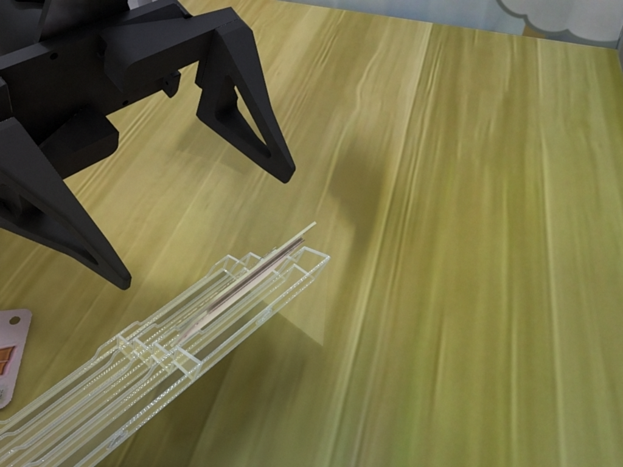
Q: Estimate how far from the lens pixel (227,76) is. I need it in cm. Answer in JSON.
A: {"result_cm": 29.2}
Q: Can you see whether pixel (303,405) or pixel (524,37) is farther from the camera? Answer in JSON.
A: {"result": "pixel (524,37)"}
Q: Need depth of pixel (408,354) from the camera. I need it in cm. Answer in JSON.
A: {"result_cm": 39.5}
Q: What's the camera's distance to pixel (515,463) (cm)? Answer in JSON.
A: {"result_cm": 34.3}
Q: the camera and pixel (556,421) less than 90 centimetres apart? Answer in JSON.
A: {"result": true}
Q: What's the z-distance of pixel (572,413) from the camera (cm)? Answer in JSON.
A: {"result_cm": 36.7}
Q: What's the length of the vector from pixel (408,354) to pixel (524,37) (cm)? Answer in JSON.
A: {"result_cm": 52.6}
